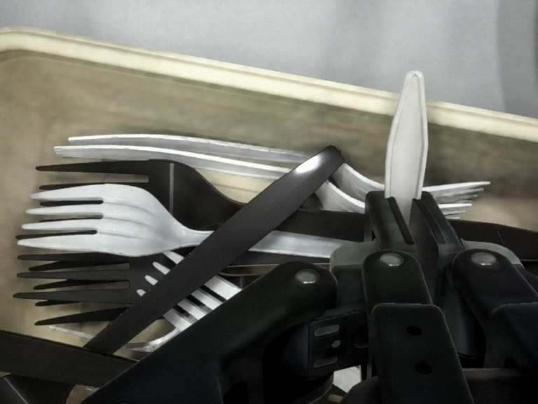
the plastic utensil at x=219, y=164 lateral side vs the fingertips: left
the plastic utensil at x=219, y=164 depth from viewpoint (centimetres): 21.2
the black plastic utensil at x=106, y=313 L/R of the fingertips: left
